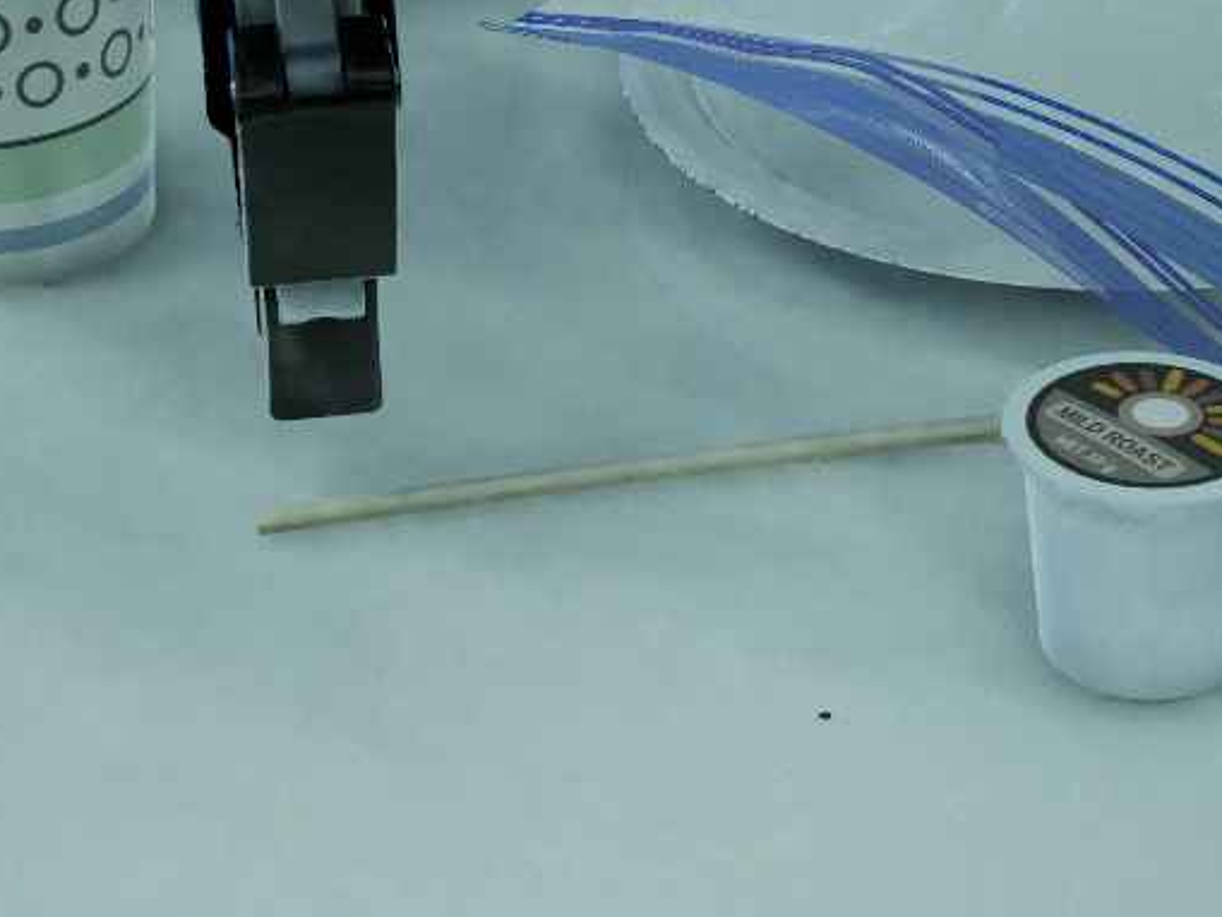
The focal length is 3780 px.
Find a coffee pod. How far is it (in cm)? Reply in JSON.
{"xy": [1127, 524], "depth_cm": 65.2}
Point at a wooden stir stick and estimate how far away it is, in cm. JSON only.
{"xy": [956, 433], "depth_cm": 74.9}
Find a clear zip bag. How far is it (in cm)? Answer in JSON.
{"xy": [1177, 44], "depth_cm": 70.3}
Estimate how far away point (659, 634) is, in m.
0.704
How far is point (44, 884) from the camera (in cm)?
65.6
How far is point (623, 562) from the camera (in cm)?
72.5
